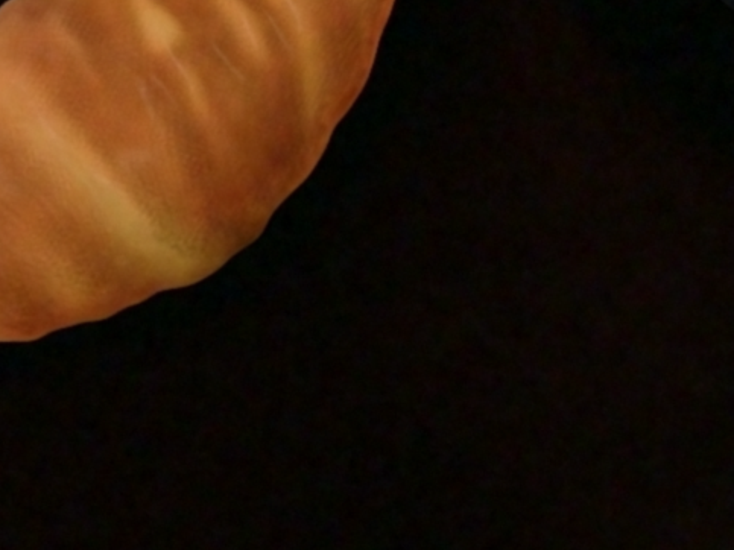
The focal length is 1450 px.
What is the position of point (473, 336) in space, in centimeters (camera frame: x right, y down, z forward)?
(2.2, 1.3, 29.8)

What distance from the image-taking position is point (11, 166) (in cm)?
28.1

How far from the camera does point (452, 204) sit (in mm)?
311

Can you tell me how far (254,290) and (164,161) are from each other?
41 millimetres

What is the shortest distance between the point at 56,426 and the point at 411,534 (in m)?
0.077

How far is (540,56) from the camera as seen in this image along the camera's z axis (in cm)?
32.4

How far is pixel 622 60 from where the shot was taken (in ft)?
1.054

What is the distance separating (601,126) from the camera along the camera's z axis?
0.315 metres

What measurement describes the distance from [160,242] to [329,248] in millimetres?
41

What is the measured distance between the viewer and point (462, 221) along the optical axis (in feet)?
1.014

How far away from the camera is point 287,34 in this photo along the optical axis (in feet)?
0.959

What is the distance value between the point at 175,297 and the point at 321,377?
3.7 centimetres

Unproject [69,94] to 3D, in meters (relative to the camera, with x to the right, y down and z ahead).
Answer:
(-0.057, -0.034, 0.275)

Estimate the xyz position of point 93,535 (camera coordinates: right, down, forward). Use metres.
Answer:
(-0.055, 0.052, 0.289)

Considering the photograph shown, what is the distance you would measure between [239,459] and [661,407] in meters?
0.085

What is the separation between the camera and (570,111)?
0.317 meters

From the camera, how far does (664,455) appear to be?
0.933ft
